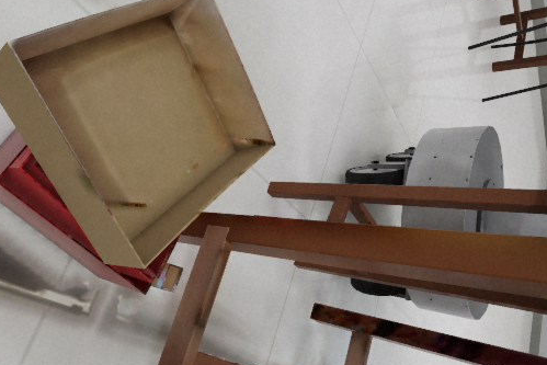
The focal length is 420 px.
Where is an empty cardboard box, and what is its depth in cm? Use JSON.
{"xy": [158, 134], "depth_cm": 57.9}
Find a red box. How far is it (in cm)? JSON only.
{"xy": [66, 243], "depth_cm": 55.9}
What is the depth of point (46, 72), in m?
0.464
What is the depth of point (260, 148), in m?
0.669
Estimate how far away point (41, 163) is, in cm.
44.7
